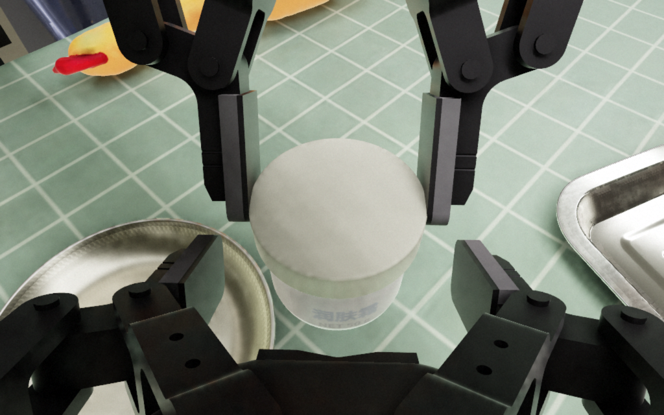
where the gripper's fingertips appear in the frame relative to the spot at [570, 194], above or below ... below
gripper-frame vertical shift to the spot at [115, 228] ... down by 0.9 inches
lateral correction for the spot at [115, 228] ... left
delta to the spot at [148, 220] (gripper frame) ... left by 4.2 inches, down by 0.8 inches, forward by 3.8 inches
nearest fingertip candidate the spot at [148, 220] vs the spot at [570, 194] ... the spot at [148, 220]
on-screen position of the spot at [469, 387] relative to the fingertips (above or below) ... below
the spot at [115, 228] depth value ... 10.0 inches
